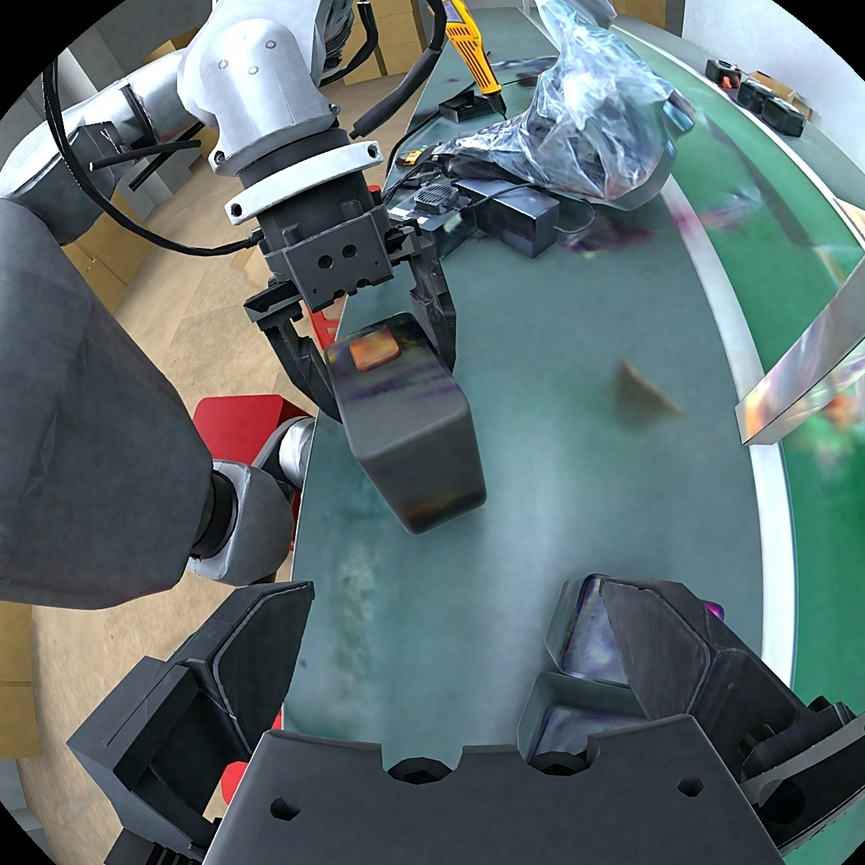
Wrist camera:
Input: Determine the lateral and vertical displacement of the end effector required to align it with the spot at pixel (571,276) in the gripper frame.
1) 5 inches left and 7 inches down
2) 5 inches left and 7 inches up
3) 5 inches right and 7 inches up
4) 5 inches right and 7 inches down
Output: 3
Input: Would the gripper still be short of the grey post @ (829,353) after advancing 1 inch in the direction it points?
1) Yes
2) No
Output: 1
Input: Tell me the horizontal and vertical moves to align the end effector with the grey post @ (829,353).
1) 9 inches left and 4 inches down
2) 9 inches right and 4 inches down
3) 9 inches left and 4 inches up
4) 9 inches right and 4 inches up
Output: 4
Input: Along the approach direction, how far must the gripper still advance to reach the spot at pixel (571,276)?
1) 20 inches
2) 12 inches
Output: 2
